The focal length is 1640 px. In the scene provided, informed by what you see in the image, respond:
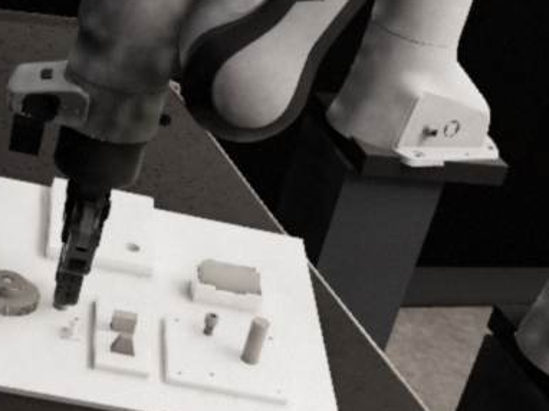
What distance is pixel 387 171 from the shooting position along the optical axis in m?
1.985

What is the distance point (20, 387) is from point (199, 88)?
0.973 feet

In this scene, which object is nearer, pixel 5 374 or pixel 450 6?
pixel 5 374

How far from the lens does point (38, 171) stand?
174.4 cm

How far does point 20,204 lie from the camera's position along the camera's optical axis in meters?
1.653

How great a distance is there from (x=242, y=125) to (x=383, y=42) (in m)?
0.697

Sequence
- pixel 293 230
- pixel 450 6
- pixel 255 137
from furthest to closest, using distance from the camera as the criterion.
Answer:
1. pixel 293 230
2. pixel 450 6
3. pixel 255 137

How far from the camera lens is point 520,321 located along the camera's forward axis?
168.1cm

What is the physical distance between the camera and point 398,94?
1970 millimetres

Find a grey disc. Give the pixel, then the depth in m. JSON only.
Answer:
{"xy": [5, 298], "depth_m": 1.465}

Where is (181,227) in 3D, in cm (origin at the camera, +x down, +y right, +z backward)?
(2.3, -9.6, -170.4)

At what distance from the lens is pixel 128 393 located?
4.598 ft

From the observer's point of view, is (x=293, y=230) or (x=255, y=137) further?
(x=293, y=230)

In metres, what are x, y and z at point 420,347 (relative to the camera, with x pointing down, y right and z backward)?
(0.286, 0.294, -3.311)

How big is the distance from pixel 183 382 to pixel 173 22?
0.315 metres

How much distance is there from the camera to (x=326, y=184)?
2.027 metres

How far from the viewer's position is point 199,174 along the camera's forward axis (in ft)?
6.059

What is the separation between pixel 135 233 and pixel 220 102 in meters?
0.377
